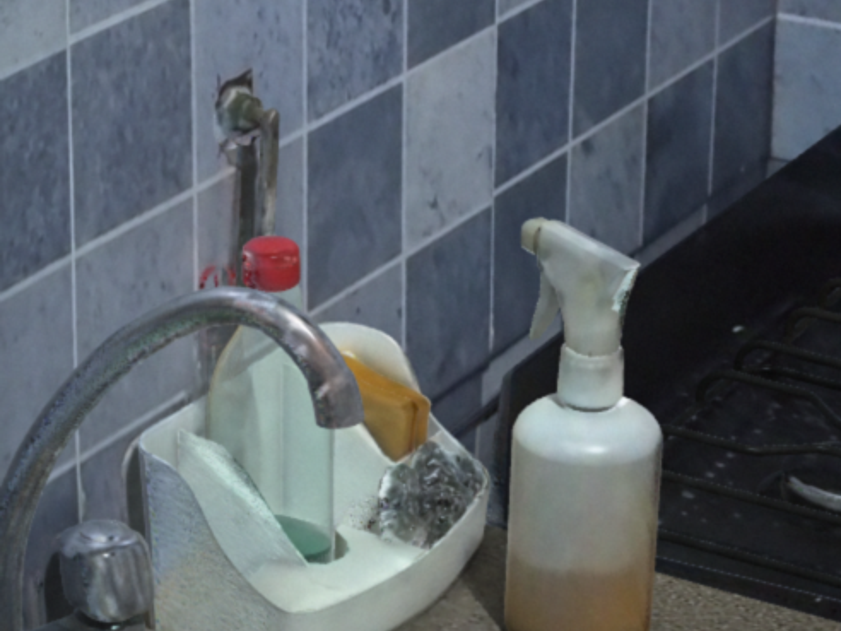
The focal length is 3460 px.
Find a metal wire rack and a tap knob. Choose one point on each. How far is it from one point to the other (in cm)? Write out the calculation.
Metal wire rack: at (725, 378), depth ~ 214.8 cm
Tap knob: at (125, 572), depth ~ 173.5 cm
Gap in the image plane ~ 33.3 cm
Depth gap = 214.8 - 173.5 = 41.3 cm
Total distance = sqrt(gap in the image plane**2 + depth gap**2) = sqrt(33.3**2 + 41.3**2) = 53.1 cm
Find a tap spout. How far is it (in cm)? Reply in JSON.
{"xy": [110, 366], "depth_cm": 158.9}
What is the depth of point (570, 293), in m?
1.783
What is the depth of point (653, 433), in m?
1.803
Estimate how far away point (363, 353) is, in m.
1.964
